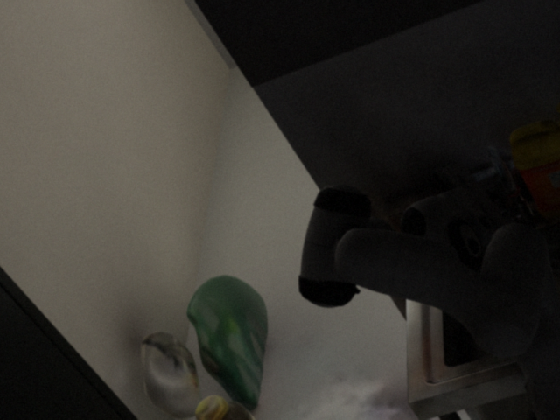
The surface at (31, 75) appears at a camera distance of 4.08 meters.
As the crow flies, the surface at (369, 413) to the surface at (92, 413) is 1.27 meters.
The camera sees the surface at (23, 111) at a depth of 3.97 meters.
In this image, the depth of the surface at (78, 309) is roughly 3.92 meters.
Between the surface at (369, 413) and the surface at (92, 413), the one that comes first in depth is the surface at (92, 413).
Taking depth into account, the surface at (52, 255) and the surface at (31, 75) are 0.57 meters apart.
